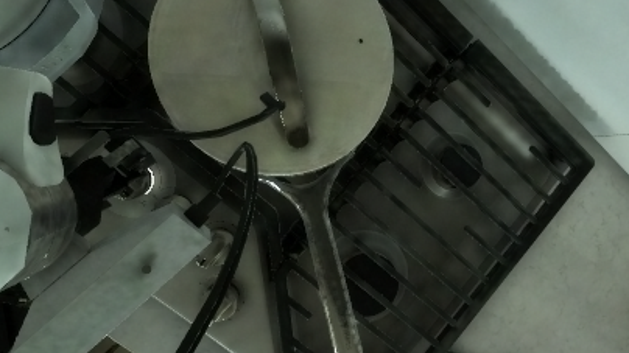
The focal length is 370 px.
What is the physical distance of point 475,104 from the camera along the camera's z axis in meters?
0.511

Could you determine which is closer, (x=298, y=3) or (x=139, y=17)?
(x=298, y=3)

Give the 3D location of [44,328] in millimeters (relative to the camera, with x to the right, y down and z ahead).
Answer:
(-164, 96, 261)

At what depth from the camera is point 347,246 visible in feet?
1.674

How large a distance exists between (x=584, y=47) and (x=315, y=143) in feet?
1.148

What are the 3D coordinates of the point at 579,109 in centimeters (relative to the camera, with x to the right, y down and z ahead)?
(39.0, -9.7, 48.7)

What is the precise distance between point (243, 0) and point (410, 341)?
46.8cm

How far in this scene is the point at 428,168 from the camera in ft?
1.681

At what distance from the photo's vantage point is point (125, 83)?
17.57 inches

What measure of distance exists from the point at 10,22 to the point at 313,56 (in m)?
0.229

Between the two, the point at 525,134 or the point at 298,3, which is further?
the point at 525,134

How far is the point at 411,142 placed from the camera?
1.484ft

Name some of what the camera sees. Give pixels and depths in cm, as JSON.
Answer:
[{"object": "hob grate", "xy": [455, 38], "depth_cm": 44.8}]

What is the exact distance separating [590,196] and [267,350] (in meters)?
0.522

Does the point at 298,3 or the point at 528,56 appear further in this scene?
the point at 528,56

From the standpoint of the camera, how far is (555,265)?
1.705 feet

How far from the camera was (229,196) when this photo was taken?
0.479 m

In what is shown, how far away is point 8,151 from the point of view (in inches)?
8.77
